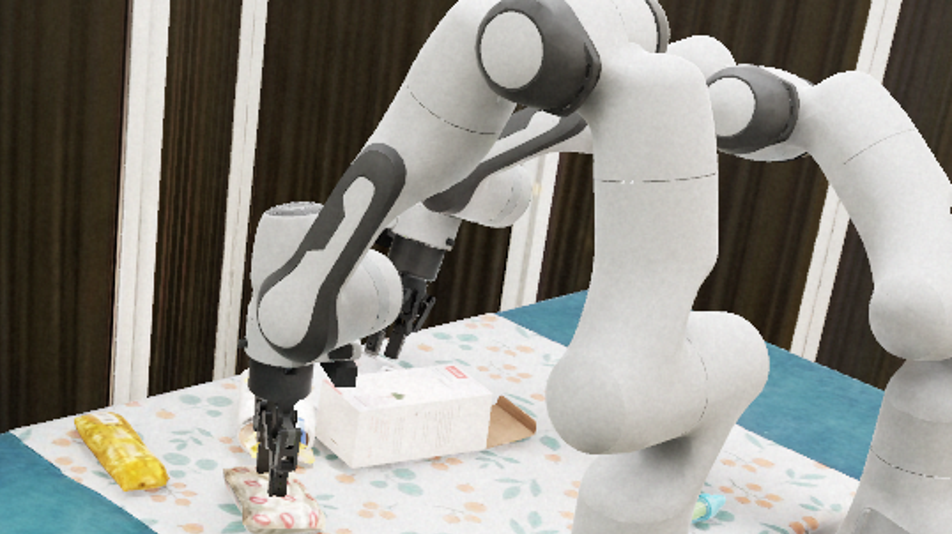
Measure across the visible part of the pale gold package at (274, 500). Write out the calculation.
Real size ≈ 9.8 cm
Opposite edges: (233, 500), (316, 500)
Apparent size = 316 − 233 = 83 px
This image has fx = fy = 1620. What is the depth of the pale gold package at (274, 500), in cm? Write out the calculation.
Distance = focal length × real size / apparent size = 1620 × 9.8 / 83 = 191.3 cm
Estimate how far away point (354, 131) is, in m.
2.923
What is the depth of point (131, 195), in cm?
244.6
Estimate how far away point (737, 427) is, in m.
2.270
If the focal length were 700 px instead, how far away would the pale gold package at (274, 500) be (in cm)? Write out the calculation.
Distance = focal length × real size / apparent size = 700 × 9.8 / 83 = 82.7 cm
